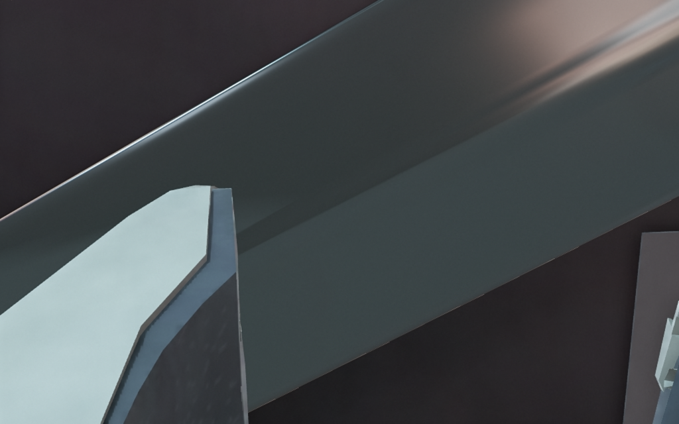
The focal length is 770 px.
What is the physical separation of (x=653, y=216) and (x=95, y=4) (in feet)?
0.240

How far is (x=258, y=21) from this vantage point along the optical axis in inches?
3.55

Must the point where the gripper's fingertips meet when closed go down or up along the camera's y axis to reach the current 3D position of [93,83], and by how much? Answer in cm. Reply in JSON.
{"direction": "up", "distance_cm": 1.9}

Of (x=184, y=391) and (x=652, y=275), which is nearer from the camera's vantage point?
(x=184, y=391)

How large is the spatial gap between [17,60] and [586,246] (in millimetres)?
74

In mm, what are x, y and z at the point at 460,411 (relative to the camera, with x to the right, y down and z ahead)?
(17, 28, 107)

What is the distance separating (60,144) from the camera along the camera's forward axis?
9.5cm

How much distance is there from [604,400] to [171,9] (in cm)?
7.7

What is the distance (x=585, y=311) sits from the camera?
102 millimetres

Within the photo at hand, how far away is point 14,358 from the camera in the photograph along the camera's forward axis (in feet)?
0.132

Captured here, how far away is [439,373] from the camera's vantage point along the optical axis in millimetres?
105

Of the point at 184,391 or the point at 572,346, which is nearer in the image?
the point at 184,391

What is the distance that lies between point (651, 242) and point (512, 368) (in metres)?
0.025

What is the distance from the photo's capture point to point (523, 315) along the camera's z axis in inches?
4.02

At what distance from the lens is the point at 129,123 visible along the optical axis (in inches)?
3.70

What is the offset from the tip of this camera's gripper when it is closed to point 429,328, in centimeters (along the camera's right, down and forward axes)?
(0.3, 1.2, 3.2)

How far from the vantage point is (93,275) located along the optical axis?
4.7cm

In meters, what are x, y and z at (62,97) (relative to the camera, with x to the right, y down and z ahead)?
(-0.033, -0.014, 0.093)

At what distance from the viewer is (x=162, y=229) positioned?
5.1 cm

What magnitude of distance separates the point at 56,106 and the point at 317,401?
5.1 cm

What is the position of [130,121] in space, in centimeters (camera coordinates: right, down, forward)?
(-2.5, -1.1, 9.4)

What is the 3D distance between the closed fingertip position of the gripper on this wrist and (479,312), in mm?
34

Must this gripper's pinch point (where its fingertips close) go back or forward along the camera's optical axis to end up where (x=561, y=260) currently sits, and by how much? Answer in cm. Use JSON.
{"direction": "forward", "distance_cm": 2.9}
